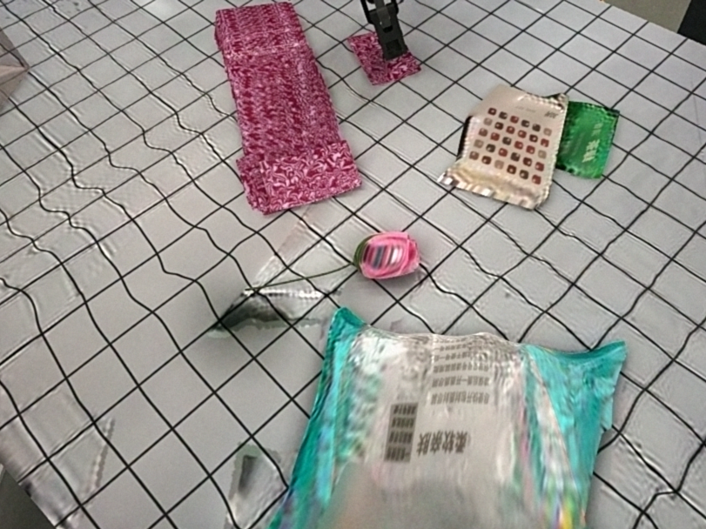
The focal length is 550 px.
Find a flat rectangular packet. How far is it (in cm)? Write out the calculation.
Pixel: (507, 169)
Endpoints: (463, 126), (557, 153)
Size in the image = sqrt((557 - 463)^2 + (153 - 126)^2) = 98 px
True size: about 9.7 cm
Distance from the camera = focal length * true size / size in the image = 550 * 9.7 / 98 = 54.4 cm
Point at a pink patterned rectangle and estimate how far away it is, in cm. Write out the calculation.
Pixel: (316, 181)
Endpoints: (265, 187), (355, 164)
Size in the image = sqrt((355 - 265)^2 + (187 - 164)^2) = 93 px
True size: about 8.8 cm
Distance from the camera = focal length * true size / size in the image = 550 * 8.8 / 93 = 52.0 cm
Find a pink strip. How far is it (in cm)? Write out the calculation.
Pixel: (304, 111)
Endpoints: (236, 111), (329, 94)
Size in the image = sqrt((329 - 236)^2 + (111 - 94)^2) = 95 px
True size: about 9.9 cm
Distance from the camera = focal length * true size / size in the image = 550 * 9.9 / 95 = 57.3 cm
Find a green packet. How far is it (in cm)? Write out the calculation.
Pixel: (579, 137)
Endpoints: (561, 134), (611, 145)
Size in the image = sqrt((611 - 561)^2 + (145 - 134)^2) = 51 px
True size: about 4.8 cm
Distance from the camera = focal length * true size / size in the image = 550 * 4.8 / 51 = 51.8 cm
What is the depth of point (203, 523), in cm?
38.4
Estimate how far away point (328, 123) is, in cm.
56.4
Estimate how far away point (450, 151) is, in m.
0.544
